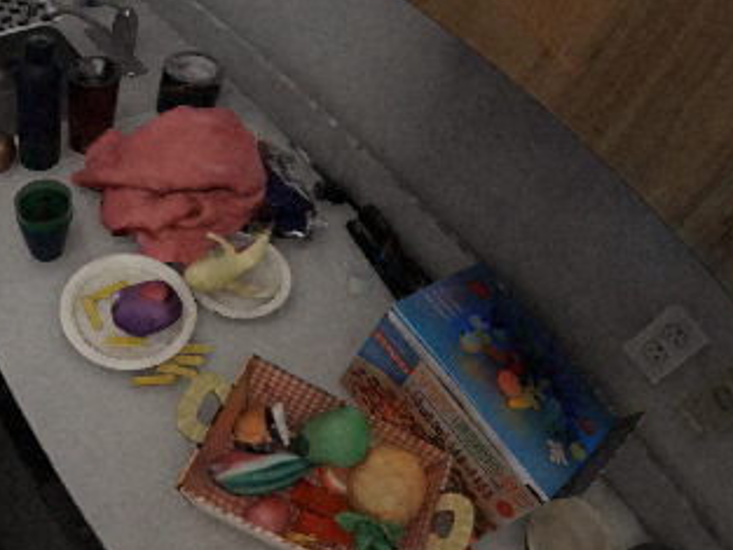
In the real scene, the green toy at (338, 438) and the round fruit at (389, 483) are separated by 7.2 cm, point to point.
In this image, the depth of the coral red cloth at (136, 179) is roughly 75.9 cm.
Of the two, the green toy at (338, 438) and the spot at pixel (668, 497), the one nearest the camera is the green toy at (338, 438).
The vector from the coral red cloth at (136, 179) to the purple toy at (153, 312) has a length of 21.7 cm.
The camera is separated from the blue cardboard box at (495, 361) by 64.5 cm.
The difference in camera distance, the spot at pixel (277, 289) minus the purple toy at (153, 312), is 15.2 cm.
The round fruit at (389, 483) lies at roughly 57.7 cm from the camera.
Behind the spot at pixel (647, 155), at a greater camera distance, sits the spot at pixel (340, 476), by 31.7 cm.
